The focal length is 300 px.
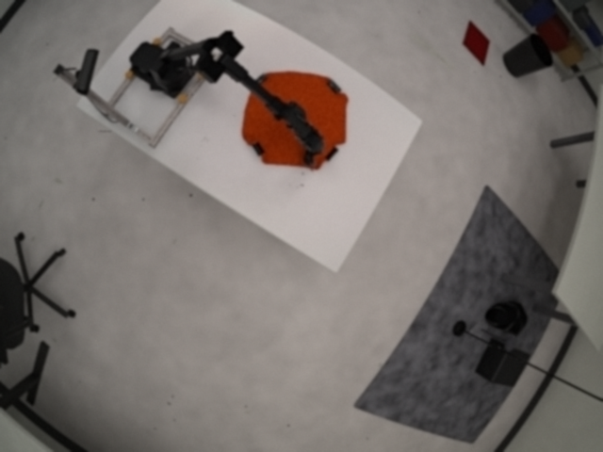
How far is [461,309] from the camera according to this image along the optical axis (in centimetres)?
179.6

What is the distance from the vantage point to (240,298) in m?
1.56

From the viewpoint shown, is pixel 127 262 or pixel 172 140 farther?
pixel 127 262

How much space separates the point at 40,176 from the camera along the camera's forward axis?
4.361ft

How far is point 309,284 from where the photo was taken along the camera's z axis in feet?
5.32

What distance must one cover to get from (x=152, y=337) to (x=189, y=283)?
408 millimetres

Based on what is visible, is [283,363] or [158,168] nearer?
[158,168]

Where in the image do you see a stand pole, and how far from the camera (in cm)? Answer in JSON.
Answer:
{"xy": [459, 330], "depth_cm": 177.9}

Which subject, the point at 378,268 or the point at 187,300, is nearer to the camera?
the point at 187,300

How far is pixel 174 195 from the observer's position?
1486 mm

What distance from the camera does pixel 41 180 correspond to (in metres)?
1.33

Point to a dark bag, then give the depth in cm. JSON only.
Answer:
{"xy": [512, 314], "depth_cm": 169.2}

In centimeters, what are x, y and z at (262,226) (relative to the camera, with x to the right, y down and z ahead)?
(-11.0, 0.1, 84.0)

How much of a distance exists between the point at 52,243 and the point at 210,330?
1.10 m

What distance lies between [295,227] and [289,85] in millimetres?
427

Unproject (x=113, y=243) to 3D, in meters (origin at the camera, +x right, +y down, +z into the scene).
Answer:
(-1.031, 0.096, 1.433)

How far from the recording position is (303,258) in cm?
161.1

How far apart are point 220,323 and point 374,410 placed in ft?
3.87

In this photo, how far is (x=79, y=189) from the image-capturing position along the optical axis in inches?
54.53
